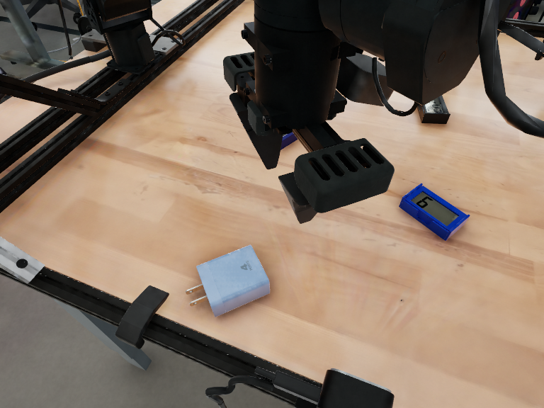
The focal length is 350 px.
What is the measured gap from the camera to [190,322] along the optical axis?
0.314 m

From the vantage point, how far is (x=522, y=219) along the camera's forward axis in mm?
380

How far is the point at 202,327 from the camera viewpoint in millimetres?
311

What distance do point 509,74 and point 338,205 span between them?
1.801 ft

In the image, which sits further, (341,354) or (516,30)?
(341,354)

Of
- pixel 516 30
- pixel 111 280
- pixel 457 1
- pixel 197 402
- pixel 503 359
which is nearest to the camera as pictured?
pixel 457 1

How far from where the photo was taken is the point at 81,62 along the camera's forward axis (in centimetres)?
57.4

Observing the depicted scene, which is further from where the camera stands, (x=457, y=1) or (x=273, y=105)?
(x=273, y=105)

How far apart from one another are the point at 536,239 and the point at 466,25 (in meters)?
0.319

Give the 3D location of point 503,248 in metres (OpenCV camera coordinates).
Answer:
(0.238, 0.045, 0.357)

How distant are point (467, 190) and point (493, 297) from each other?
0.136 metres

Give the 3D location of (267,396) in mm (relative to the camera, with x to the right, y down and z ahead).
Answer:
(-14, 564, 1020)

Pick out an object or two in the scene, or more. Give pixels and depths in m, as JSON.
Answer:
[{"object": "light blue block", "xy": [230, 278], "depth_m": 0.311}]

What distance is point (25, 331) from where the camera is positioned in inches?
45.79

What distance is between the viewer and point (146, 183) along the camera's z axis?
430mm

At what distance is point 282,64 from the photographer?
0.203 meters

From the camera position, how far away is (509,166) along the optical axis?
433 millimetres

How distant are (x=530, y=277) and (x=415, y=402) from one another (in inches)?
6.87
